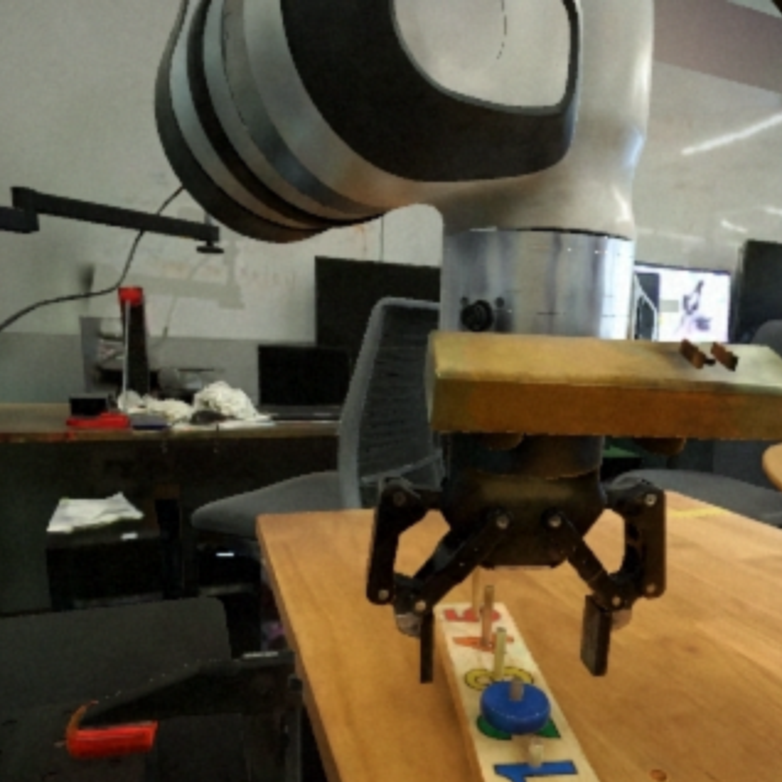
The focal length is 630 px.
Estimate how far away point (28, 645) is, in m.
0.416
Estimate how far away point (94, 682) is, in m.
0.377
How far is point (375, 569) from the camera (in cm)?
30.1
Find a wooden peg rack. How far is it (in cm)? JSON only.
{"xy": [522, 766], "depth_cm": 30.5}
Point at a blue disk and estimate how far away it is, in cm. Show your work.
Pixel: (515, 716)
Opposite edges: (479, 708), (550, 708)
Span in pixels = 550 - 479 = 71 px
Actual span ~ 3.7 cm
Depth = focal length * actual span / span in pixels = 630 * 3.7 / 71 = 32.8 cm
